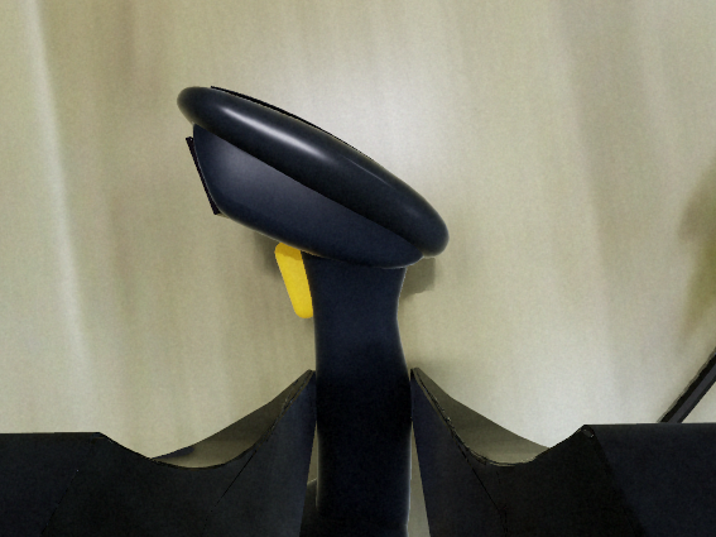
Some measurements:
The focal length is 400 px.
A straight line from the spot at pixel 326,244 to the dark barcode scanner at 275,171 would be 2.5cm long.
From the camera's viewpoint, the closer of the spot at pixel 282,460 and the spot at pixel 379,404 is the spot at pixel 282,460.
The range from the camera to the spot at pixel 287,204 is 11.6cm.
The spot at pixel 379,404 and the spot at pixel 282,460 sit about 4.2cm from each other.
In the real scene, the spot at pixel 354,273 and the spot at pixel 297,446 are separated by 5.3cm, point to point.
